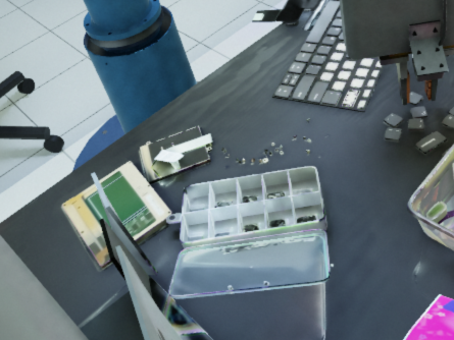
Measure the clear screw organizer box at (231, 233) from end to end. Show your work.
Actual size: about 13.4 cm
Opposite edges: (179, 239), (327, 223)
Size in pixels = sqrt((327 - 179)^2 + (239 - 223)^2) = 149 px
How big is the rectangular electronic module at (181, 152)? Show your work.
Actual size: about 6.8 cm
Opposite edges: (144, 164), (205, 145)
Size in pixels = sqrt((205 - 144)^2 + (164 - 145)^2) = 64 px
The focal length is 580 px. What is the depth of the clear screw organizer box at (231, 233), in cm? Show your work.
Depth = focal length * actual size / size in pixels = 580 * 13.4 / 149 = 52.2 cm
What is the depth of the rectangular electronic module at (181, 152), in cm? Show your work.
Depth = focal length * actual size / size in pixels = 580 * 6.8 / 64 = 61.6 cm
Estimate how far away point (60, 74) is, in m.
2.07
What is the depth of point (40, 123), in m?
1.89
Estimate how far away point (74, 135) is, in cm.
181.1
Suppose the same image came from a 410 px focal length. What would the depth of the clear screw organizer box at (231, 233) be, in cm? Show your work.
Depth = focal length * actual size / size in pixels = 410 * 13.4 / 149 = 36.9 cm
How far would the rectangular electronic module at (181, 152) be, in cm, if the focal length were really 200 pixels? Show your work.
Depth = focal length * actual size / size in pixels = 200 * 6.8 / 64 = 21.2 cm
